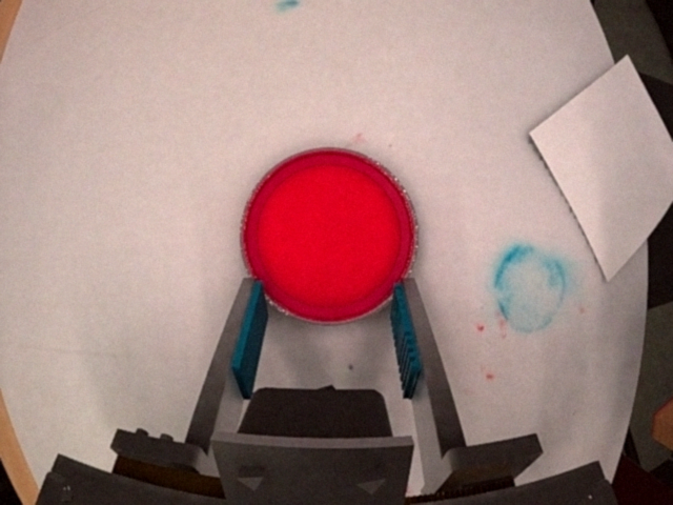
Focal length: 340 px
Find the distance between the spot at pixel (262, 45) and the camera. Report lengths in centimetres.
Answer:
It's about 15.6 cm away.
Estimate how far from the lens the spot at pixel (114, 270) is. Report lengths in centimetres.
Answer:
The camera is 15.9 cm from the spot at pixel (114, 270).
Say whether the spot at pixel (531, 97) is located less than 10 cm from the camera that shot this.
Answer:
Nope.
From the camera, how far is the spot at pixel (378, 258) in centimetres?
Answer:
The depth is 14.4 cm.
